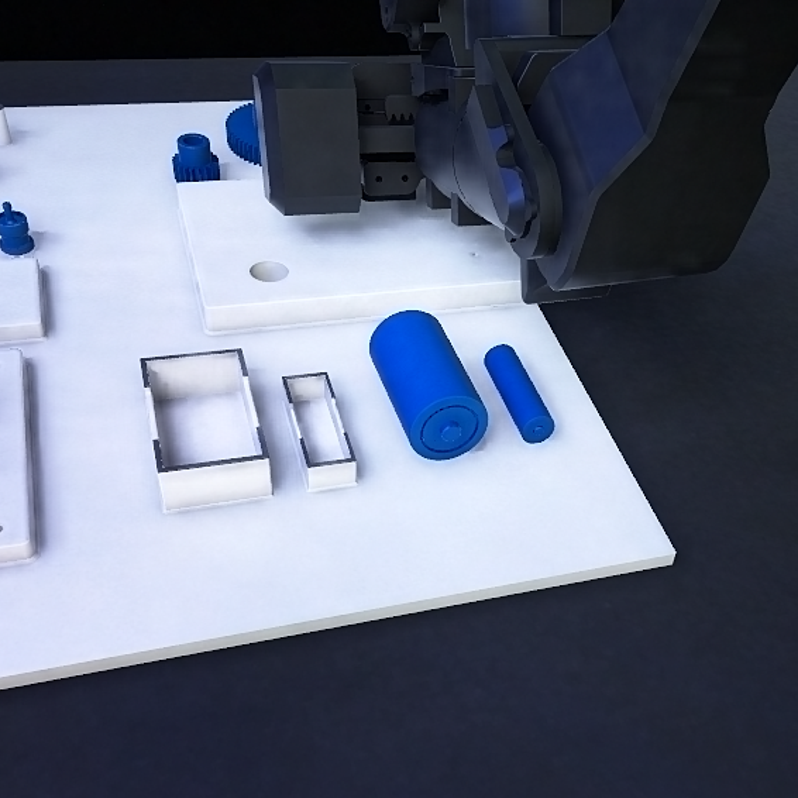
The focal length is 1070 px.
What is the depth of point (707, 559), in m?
0.421
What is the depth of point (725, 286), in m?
0.559
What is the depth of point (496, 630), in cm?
38.3
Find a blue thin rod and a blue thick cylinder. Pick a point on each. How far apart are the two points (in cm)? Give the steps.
Blue thin rod: at (532, 409), depth ≈ 43.6 cm
Blue thick cylinder: at (436, 413), depth ≈ 41.0 cm
Gap across the image ≈ 3.6 cm
Depth gap = 43.6 − 41.0 = 2.6 cm
Distance = √(gap across the image² + depth gap²) = √(3.6² + 2.6²) = 4.4 cm
